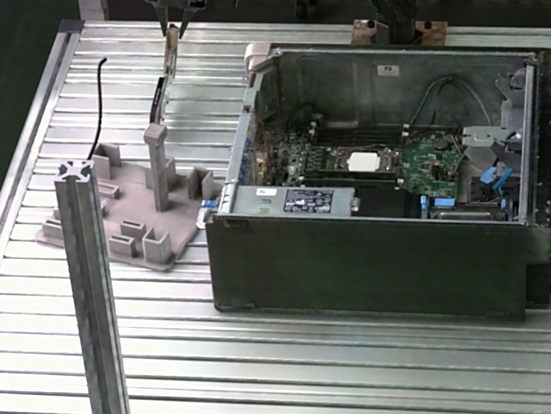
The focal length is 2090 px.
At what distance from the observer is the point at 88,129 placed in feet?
10.792

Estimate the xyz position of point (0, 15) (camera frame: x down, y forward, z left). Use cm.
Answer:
(-46.4, 509.1, 67.0)

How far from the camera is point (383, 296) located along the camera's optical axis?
2872 millimetres

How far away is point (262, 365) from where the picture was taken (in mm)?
2839

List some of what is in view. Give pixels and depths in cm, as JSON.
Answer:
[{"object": "expansion card", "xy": [163, 82], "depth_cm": 323.8}]

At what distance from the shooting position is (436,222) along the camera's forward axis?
2.784 meters

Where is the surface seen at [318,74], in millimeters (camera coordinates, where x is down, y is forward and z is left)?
(-199, 3154, -65)

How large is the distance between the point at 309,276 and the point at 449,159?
37.7cm

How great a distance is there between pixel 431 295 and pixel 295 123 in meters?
0.469

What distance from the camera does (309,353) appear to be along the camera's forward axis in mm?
2853

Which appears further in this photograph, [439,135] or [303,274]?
[439,135]

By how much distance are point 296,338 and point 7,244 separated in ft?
1.590

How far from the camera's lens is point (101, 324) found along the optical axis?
8.124 feet

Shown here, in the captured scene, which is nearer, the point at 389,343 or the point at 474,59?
the point at 389,343

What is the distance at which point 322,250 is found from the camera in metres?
2.833

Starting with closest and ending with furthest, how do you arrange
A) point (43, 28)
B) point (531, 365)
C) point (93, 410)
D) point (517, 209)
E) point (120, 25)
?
point (93, 410) < point (531, 365) < point (517, 209) < point (120, 25) < point (43, 28)

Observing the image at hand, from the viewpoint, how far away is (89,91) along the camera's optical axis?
337.0cm

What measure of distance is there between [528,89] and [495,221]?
0.304 metres
